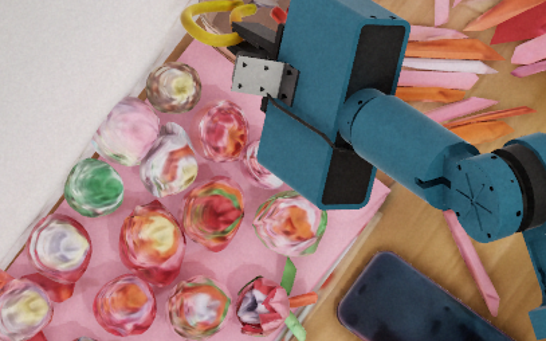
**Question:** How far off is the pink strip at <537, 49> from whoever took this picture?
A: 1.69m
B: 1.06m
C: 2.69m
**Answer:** A

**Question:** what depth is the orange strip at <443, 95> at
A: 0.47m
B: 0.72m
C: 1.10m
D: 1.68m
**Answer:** D

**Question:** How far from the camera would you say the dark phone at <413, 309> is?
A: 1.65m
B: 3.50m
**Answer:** A

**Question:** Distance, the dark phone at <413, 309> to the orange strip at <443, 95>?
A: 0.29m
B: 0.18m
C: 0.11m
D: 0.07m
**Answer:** B

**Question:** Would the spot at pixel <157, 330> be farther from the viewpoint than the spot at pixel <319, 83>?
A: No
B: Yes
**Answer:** B

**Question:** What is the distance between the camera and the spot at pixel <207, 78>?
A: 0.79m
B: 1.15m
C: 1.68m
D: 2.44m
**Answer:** C

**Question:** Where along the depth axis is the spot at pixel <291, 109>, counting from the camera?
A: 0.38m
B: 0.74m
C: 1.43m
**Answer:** C

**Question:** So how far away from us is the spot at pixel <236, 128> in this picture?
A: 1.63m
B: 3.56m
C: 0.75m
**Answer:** A

